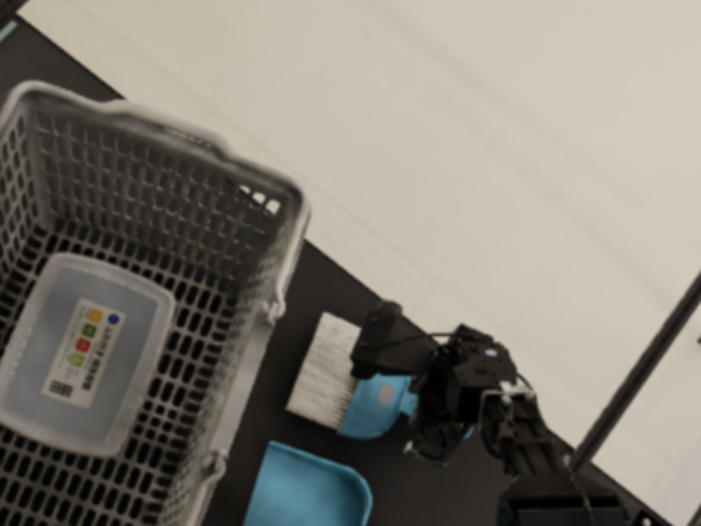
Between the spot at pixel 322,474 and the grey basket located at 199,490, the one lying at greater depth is the spot at pixel 322,474.
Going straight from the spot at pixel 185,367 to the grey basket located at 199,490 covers 0.31 m.
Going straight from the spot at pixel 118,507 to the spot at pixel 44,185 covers 0.36 m.
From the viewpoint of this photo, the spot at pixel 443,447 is 1.57 m away.
